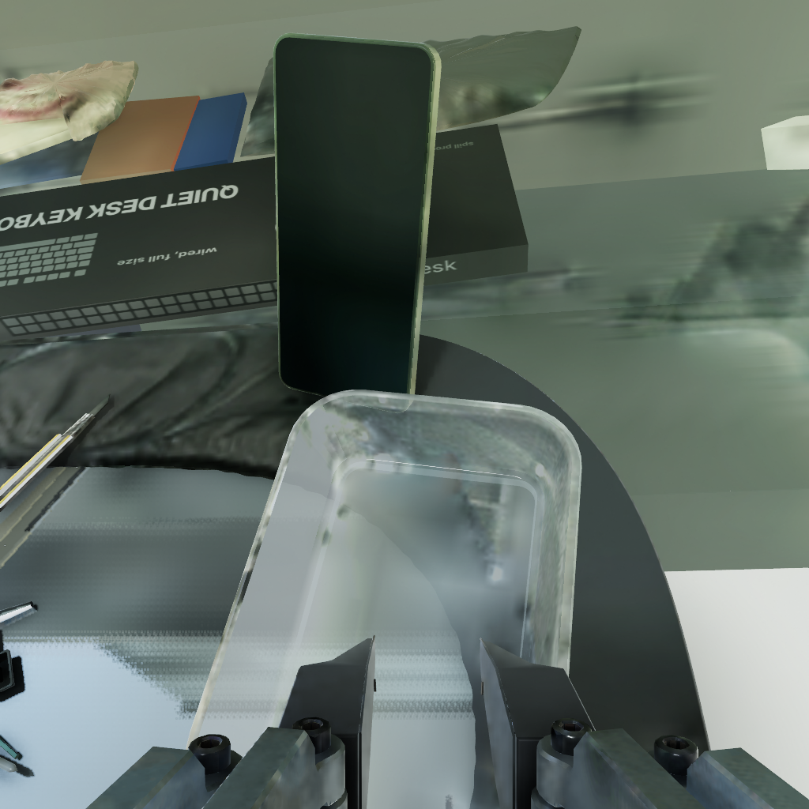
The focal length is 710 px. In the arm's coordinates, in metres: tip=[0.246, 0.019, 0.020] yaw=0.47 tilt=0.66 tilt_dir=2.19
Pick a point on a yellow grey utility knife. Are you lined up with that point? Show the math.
Yellow grey utility knife: at (25, 474)
Where the gripper would land, going straight down: (455, 747)
Gap right in the image ~ -0.205 m
Gap up in the image ~ 0.127 m
Image right, in the arm's axes = (cos(yaw), sin(yaw)) = (cos(0.47), sin(0.47)) = (0.892, 0.453)
Image up, in the arm's axes = (-sin(yaw), cos(yaw)) = (-0.453, 0.892)
Move = gap right * image right + gap up * image up = -0.205 * (0.892, 0.453) + 0.127 * (-0.453, 0.892) = (-0.240, 0.020) m
Goal = tip + move = (0.246, 0.019) + (-0.240, 0.020) = (0.006, 0.039) m
Distance to move = sqrt((-0.240)**2 + 0.020**2) = 0.241 m
Lined up (within 0.02 m)? 0.241 >= 0.02, so no
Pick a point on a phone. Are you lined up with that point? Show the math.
Phone: at (362, 334)
Where the gripper would land, going straight down: (455, 747)
Gap right in the image ~ -0.035 m
Gap up in the image ~ 0.172 m
Image right, in the arm's axes = (cos(yaw), sin(yaw)) = (cos(0.47), sin(0.47)) = (0.892, 0.453)
Image up, in the arm's axes = (-sin(yaw), cos(yaw)) = (-0.453, 0.892)
Move = gap right * image right + gap up * image up = -0.035 * (0.892, 0.453) + 0.172 * (-0.453, 0.892) = (-0.109, 0.138) m
Goal = tip + move = (0.246, 0.019) + (-0.109, 0.138) = (0.137, 0.157) m
Distance to move = sqrt((-0.109)**2 + 0.138**2) = 0.176 m
Lined up (within 0.02 m)? 0.176 >= 0.02, so no
